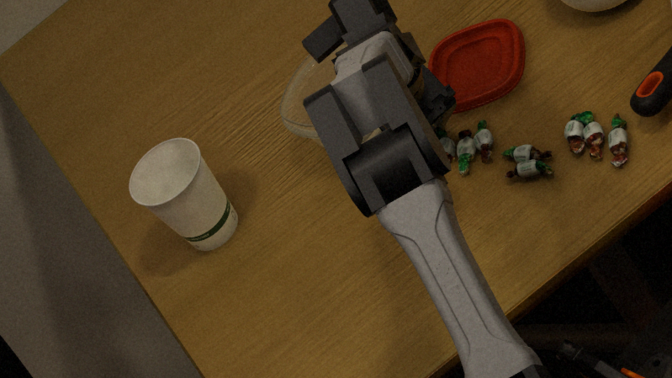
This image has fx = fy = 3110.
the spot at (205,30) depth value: 3.65 metres.
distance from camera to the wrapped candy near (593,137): 3.21 metres.
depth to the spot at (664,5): 3.30 metres.
